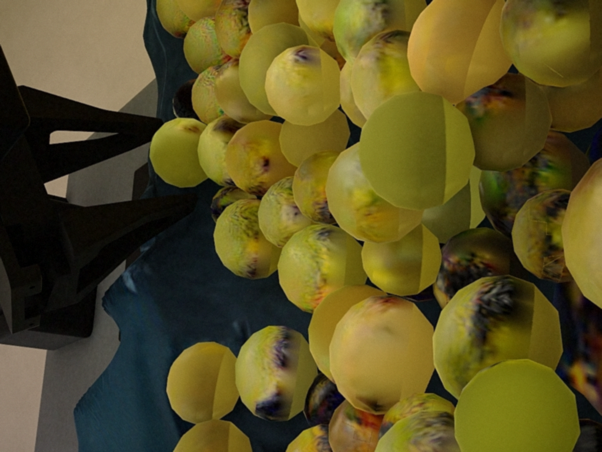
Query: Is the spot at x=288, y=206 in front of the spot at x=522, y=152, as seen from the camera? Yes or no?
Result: no
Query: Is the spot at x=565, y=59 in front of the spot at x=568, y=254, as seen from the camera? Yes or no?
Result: no
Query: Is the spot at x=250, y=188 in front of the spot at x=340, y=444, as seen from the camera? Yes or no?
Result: no
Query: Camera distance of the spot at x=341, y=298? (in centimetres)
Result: Close to 28 centimetres.
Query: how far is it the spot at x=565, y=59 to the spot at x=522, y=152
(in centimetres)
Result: Close to 3 centimetres.
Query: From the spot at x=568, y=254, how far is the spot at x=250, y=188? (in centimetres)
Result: Somewhere around 22 centimetres.
